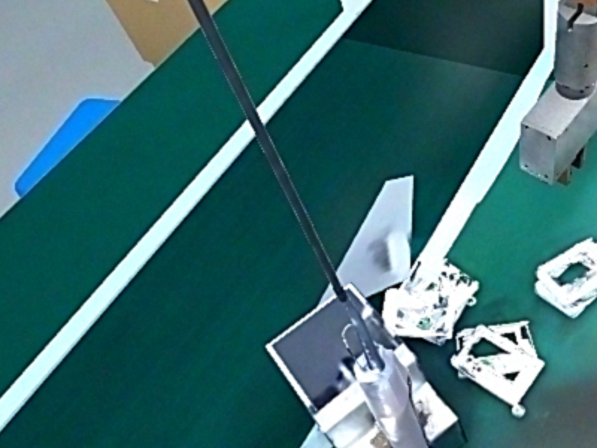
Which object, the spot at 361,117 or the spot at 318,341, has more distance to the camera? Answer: The spot at 361,117.
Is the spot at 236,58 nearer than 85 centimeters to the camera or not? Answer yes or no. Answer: No.
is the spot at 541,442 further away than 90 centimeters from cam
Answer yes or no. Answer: No.
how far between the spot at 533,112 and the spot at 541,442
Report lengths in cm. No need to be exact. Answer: Roughly 37 centimeters.
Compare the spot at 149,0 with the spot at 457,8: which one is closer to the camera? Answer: The spot at 457,8.
